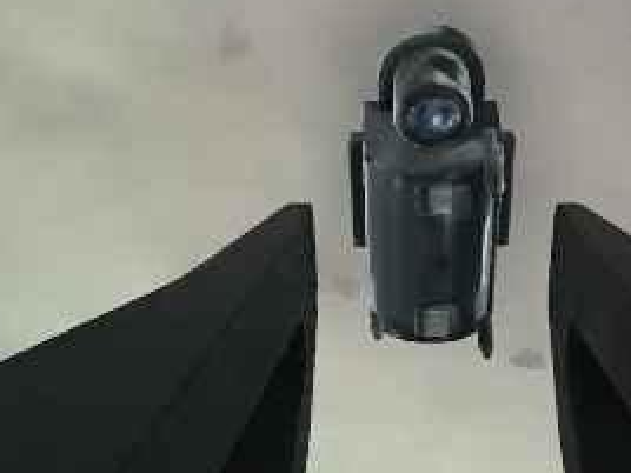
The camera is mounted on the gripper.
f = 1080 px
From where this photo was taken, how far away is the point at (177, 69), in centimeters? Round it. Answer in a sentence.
In camera coordinates, the point at (177, 69) has a depth of 12 cm.
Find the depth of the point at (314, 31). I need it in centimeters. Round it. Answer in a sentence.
The estimated depth of the point at (314, 31) from the camera is 12 cm.
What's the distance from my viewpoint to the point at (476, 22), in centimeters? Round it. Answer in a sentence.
The scene depth at the point at (476, 22) is 12 cm.
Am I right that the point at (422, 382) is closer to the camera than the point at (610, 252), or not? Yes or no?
No
